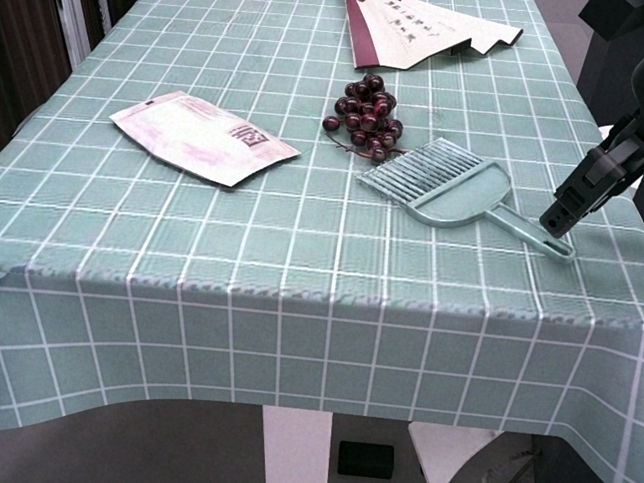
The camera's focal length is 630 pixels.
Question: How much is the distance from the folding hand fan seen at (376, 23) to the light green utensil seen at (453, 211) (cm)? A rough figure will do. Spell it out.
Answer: forty-one centimetres

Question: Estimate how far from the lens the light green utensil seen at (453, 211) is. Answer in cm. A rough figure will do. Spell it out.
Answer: fifty-five centimetres

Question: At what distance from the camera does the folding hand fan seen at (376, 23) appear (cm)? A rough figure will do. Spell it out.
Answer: eighty-five centimetres

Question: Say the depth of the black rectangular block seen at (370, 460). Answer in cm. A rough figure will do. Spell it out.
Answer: one hundred twelve centimetres

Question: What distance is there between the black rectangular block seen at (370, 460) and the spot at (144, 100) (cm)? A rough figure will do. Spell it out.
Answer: seventy-four centimetres

